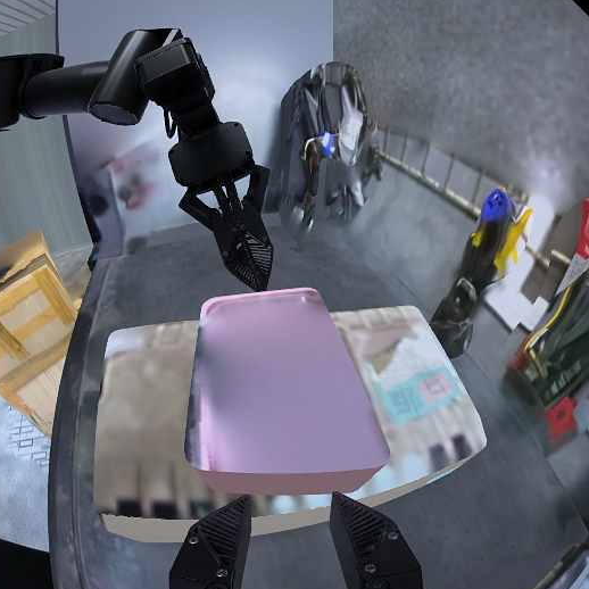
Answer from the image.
Measured point to point, pixel (158, 483) and the pink box @ (340, 484) are 13.4 centimeters apart.
The range from the camera to pixel (229, 300) is 25.1 centimeters.
The pink box @ (340, 484) appears at a camera distance of 16.6 centimeters.
In this photo, of pixel (420, 330) and pixel (158, 483), the one closer to the camera is pixel (158, 483).
Along the camera's viewing axis, pixel (453, 432) is 22.2 centimeters out.
Measured from the camera, pixel (523, 336) is 28.6 centimeters away.
The distance from the camera to pixel (430, 411) is 23.8 centimeters.
The camera sees pixel (332, 80) at a depth of 39.8 centimeters.
